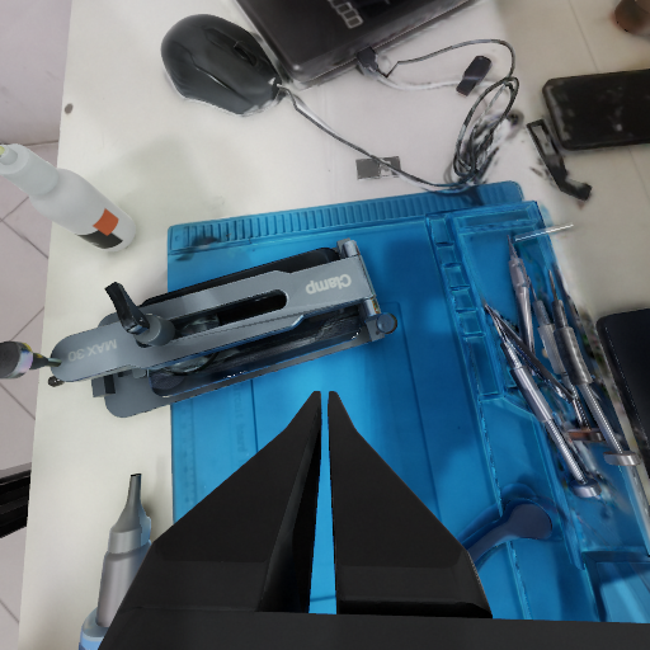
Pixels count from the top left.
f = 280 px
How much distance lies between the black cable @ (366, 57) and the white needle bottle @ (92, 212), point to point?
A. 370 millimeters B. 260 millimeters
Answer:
B. 260 millimeters
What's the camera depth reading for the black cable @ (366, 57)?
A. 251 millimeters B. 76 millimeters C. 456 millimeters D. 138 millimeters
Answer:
A. 251 millimeters
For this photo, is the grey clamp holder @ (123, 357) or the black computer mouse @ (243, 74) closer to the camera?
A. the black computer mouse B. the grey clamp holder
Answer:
B. the grey clamp holder
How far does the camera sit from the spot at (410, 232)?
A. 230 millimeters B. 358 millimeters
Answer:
A. 230 millimeters
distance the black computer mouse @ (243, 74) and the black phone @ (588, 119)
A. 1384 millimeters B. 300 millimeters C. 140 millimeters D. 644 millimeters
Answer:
B. 300 millimeters
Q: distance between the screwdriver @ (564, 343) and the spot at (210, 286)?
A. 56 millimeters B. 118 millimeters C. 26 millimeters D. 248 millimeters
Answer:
D. 248 millimeters
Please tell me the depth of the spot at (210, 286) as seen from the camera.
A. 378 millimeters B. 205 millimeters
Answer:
B. 205 millimeters
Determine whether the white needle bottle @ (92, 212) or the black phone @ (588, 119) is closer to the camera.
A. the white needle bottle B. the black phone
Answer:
A. the white needle bottle
